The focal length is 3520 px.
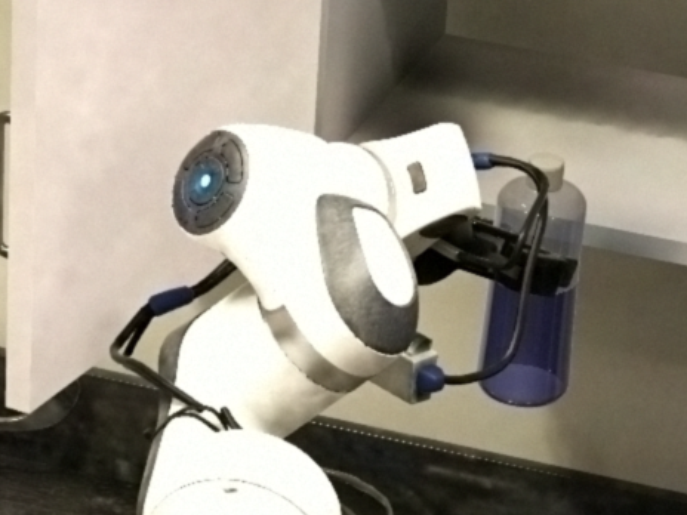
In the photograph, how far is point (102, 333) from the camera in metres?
2.392

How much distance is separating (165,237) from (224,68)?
0.412 feet

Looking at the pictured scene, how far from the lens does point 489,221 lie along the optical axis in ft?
8.147

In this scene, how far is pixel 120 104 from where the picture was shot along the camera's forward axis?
233.3 cm

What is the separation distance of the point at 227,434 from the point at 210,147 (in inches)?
9.68

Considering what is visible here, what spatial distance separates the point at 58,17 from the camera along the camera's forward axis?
2.228m

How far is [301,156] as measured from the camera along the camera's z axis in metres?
2.234

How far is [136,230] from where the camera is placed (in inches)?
94.46

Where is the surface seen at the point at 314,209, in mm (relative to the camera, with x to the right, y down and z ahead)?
(-18, -30, 2217)

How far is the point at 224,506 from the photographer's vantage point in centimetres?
197.6

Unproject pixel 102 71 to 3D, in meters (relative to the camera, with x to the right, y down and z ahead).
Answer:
(-0.156, -0.121, 2.299)

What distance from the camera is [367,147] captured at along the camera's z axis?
7.605 feet

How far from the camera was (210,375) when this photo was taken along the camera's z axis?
223.4cm

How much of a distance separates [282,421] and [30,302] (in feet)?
0.610

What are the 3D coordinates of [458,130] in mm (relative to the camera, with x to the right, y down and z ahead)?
(75, -83, 2305)
